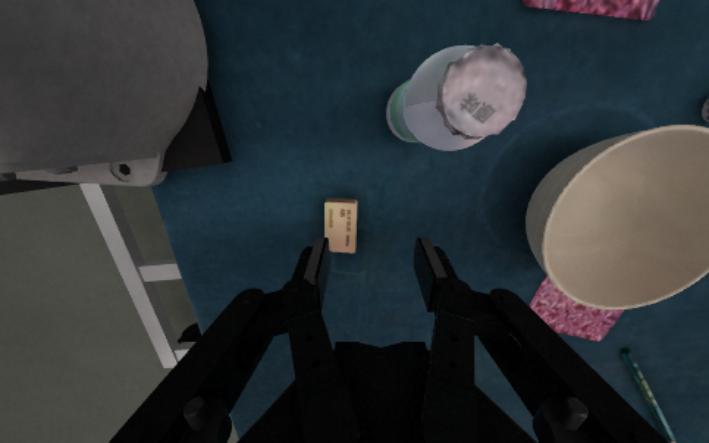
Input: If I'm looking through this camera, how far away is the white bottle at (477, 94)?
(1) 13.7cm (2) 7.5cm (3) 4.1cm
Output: (2)
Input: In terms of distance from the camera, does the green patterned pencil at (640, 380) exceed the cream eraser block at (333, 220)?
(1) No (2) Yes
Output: (2)
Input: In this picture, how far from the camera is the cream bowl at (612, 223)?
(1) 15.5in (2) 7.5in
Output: (2)
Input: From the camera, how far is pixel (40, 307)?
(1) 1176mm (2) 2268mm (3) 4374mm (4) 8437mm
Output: (1)
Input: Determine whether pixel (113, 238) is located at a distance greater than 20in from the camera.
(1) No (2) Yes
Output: (2)
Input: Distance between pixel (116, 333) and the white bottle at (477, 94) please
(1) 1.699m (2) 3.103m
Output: (1)
